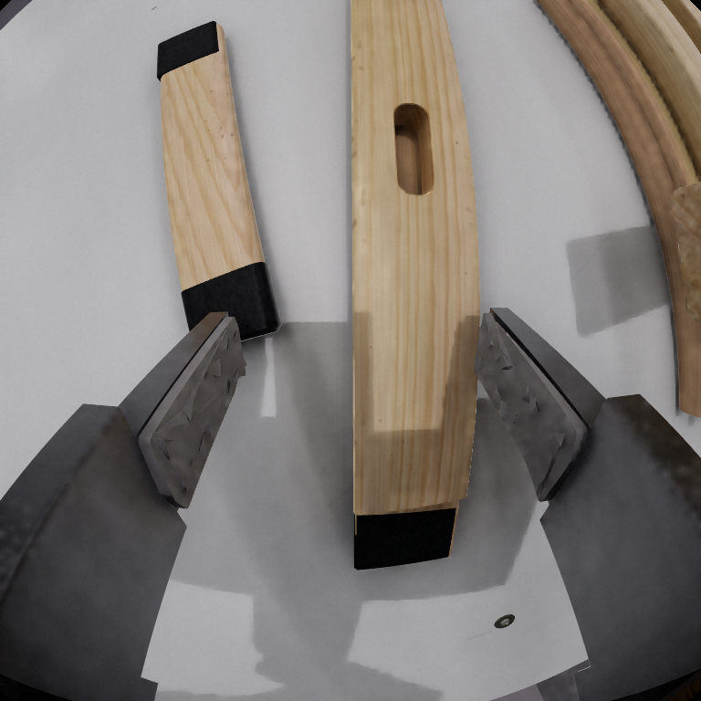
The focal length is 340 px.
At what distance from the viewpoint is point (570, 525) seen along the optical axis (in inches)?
1.40

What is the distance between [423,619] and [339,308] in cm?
14.4

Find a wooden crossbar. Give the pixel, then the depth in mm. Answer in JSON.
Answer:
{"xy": [205, 214], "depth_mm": 92}

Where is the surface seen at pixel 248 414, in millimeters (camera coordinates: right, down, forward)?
(-35, 22, 110)

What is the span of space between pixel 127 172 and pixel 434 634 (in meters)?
0.249

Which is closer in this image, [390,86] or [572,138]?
[390,86]

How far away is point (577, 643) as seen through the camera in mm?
124

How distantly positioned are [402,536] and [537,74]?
0.189 m

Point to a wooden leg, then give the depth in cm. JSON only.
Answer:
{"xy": [412, 115], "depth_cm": 8.6}

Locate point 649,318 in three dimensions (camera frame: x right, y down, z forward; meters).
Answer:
(0.128, -0.014, 0.104)

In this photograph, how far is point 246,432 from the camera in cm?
11.0

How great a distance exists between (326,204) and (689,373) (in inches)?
6.71

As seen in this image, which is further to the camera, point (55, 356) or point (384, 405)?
point (55, 356)

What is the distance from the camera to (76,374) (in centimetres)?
11.0

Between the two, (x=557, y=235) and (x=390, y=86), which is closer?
(x=390, y=86)

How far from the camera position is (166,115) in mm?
88

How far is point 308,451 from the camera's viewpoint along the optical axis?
0.363ft

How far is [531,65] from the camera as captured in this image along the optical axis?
9.4 centimetres

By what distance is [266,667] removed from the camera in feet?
0.411
